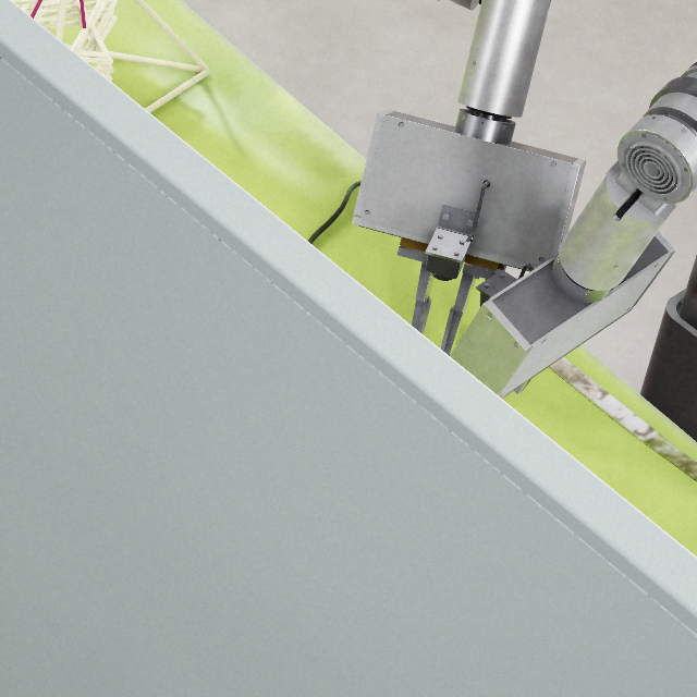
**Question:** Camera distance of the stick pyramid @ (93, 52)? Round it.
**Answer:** 2.1 meters.

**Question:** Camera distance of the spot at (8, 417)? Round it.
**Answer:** 1.3 meters.

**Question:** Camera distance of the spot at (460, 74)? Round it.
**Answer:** 3.5 meters.

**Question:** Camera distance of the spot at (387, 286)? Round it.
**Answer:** 2.0 meters.

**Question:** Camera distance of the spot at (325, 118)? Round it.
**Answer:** 3.4 meters.

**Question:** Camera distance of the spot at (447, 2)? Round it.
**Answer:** 3.6 meters.

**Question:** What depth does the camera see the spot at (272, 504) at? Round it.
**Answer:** 1.2 meters.

